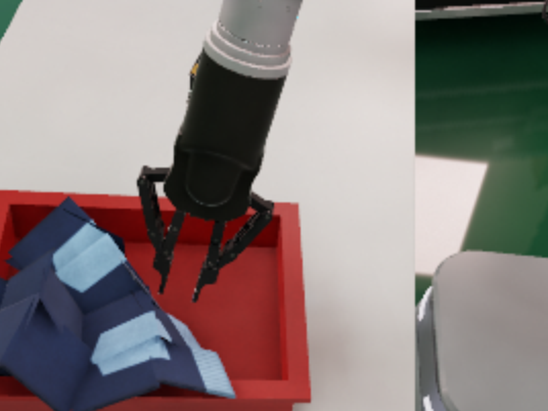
Question: What is the depth value of the trousers at <105, 328>? Report lengths in metres.
Answer: about 0.95 meters

Question: i need the depth for the point at <459, 140>
Report lengths in metres.
Answer: about 2.49 meters

Question: Estimate depth: the point at <160, 52>. Report lengths in metres.
Answer: about 1.40 meters

